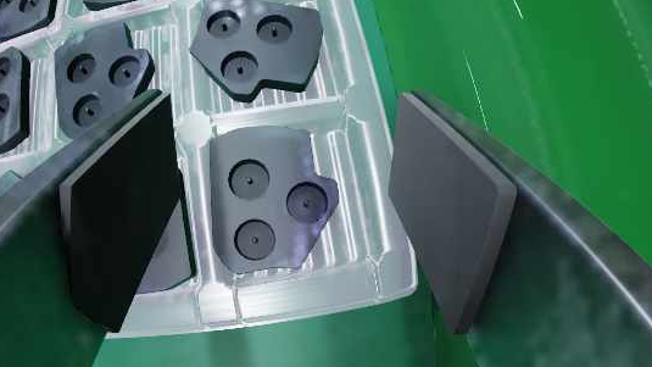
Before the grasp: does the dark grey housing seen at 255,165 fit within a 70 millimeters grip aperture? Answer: Yes.
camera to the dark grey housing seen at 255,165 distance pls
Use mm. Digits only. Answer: 129
